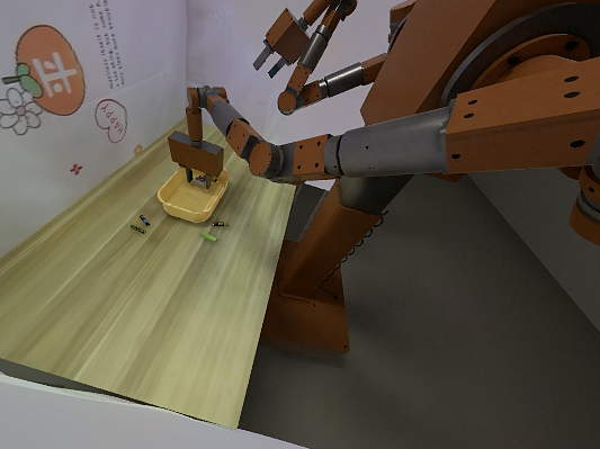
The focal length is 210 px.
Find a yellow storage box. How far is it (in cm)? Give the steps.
Pixel: (188, 203)
Opposite edges: (172, 176), (218, 203)
Size in the image = √((218 - 172)² + (203 - 176)²) = 53 px
Physical size ≈ 17.5 cm
Depth = focal length · physical size / size in the image = 210 · 17.5 / 53 = 69.3 cm
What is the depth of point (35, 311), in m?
0.444
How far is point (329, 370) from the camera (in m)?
1.161
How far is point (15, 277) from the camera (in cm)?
47.4
